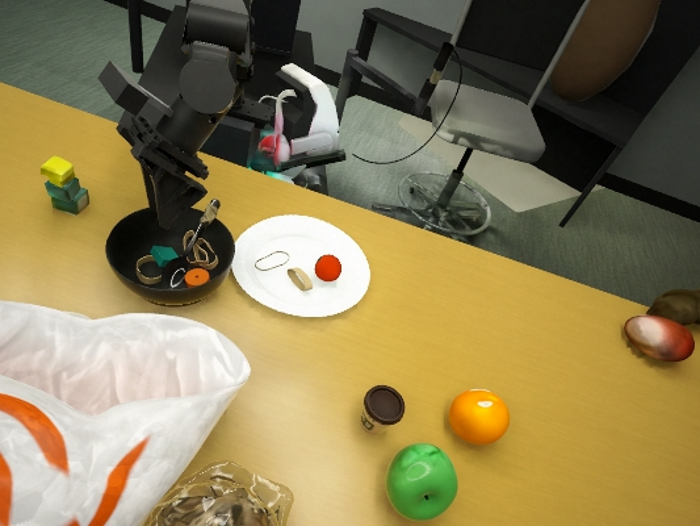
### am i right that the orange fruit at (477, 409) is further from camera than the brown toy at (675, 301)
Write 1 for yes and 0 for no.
0

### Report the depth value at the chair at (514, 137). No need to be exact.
Roughly 179 cm

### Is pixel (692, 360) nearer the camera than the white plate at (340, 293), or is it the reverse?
The white plate at (340, 293)

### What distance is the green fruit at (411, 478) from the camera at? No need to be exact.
Roughly 50 cm

